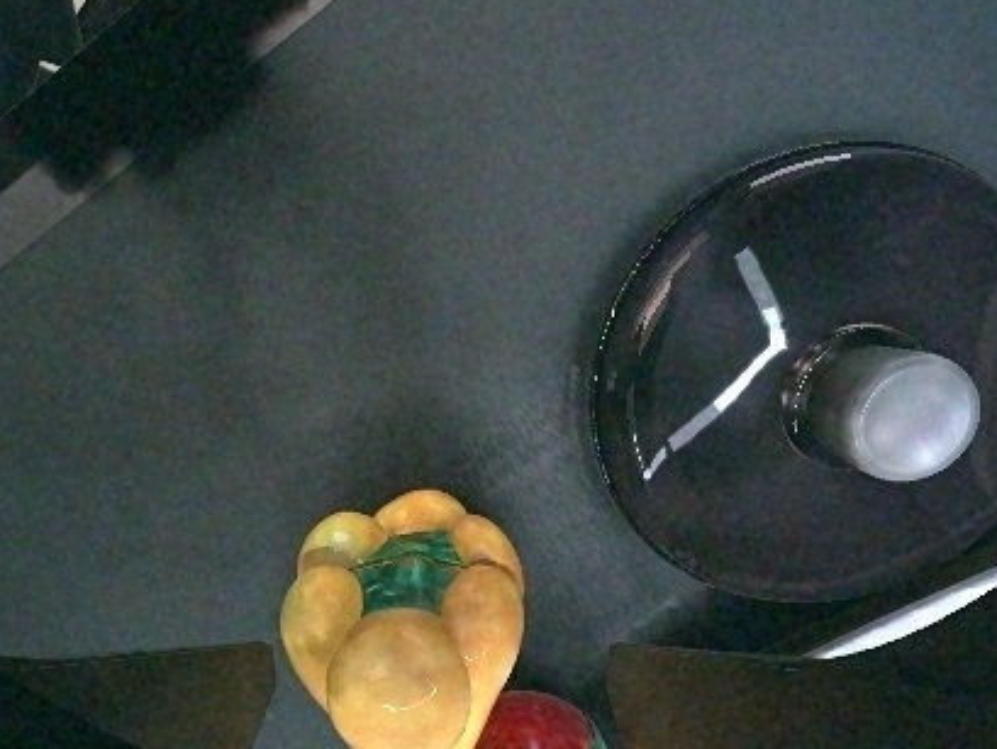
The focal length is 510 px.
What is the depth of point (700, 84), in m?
0.12
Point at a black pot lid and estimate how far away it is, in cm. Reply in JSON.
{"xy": [881, 330], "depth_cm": 10.8}
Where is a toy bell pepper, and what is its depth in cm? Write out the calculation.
Pixel: (427, 528)
Edges: (312, 529), (511, 545)
Apparent span = sqrt((511 - 312)**2 + (545 - 529)**2) = 200 px
Real span ~ 4.3 cm
Distance = focal length * real span / apparent span = 510 * 4.3 / 200 = 11.0 cm
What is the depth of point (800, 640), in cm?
12.7
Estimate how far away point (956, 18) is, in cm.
11.5
